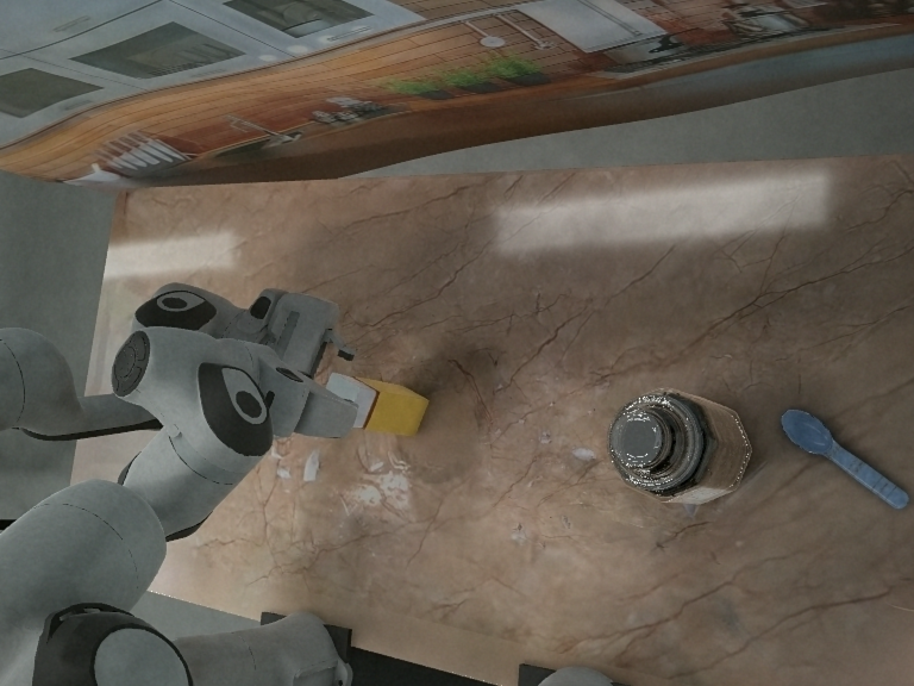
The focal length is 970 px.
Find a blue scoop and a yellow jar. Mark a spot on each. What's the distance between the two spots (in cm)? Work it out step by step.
Blue scoop: pixel (820, 440), depth ≈ 101.2 cm
Yellow jar: pixel (393, 416), depth ≈ 127.2 cm
Gap across the image ≈ 46.3 cm
Depth gap = 127.2 - 101.2 = 26.0 cm
Distance = √(gap across the image² + depth gap²) = √(46.3² + 26.0²) = 53.1 cm
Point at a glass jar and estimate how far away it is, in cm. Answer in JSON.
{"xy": [700, 479], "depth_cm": 96.3}
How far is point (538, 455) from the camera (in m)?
1.207
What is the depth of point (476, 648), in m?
1.214
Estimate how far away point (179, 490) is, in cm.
96.0
